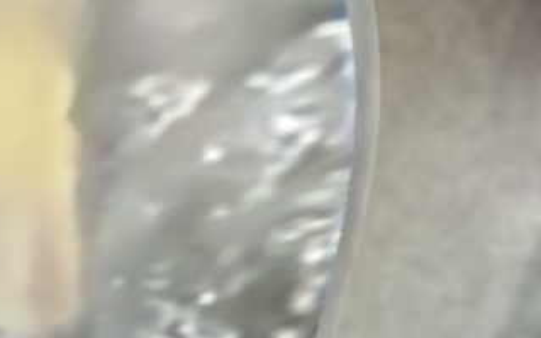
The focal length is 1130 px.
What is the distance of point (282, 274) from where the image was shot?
13.8 centimetres

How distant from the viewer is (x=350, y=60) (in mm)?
137

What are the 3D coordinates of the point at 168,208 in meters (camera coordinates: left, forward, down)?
(0.012, 0.131, 0.004)

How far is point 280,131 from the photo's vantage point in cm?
13.3

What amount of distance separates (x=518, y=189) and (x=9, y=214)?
16.8 centimetres

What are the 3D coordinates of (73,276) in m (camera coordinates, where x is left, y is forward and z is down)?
(0.022, 0.131, 0.012)

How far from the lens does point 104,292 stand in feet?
0.432

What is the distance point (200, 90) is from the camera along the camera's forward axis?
12.9cm

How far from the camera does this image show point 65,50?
12.5cm

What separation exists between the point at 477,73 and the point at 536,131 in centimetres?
2.0

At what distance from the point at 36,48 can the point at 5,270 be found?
0.084ft

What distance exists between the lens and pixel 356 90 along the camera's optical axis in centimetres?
13.9

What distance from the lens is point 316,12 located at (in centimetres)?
13.3

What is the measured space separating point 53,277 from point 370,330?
0.161 m

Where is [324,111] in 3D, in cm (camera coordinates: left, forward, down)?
(-0.7, 13.6, -0.7)

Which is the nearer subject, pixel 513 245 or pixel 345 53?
pixel 345 53

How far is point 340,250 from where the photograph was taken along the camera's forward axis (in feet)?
0.472
